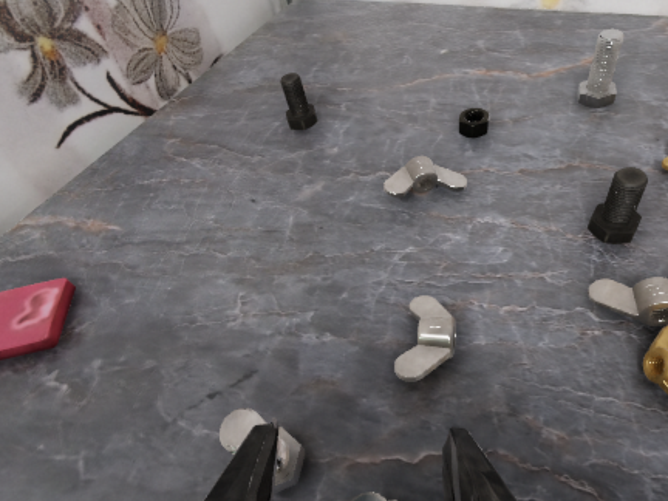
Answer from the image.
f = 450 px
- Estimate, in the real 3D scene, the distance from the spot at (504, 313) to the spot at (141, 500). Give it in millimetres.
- approximately 195 millimetres
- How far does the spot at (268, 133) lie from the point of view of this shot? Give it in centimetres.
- approximately 38.4 centimetres
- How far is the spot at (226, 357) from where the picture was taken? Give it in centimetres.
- approximately 25.2 centimetres
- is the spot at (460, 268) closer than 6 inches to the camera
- no
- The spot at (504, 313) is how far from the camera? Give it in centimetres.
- approximately 23.0 centimetres
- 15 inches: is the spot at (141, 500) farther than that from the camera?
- no
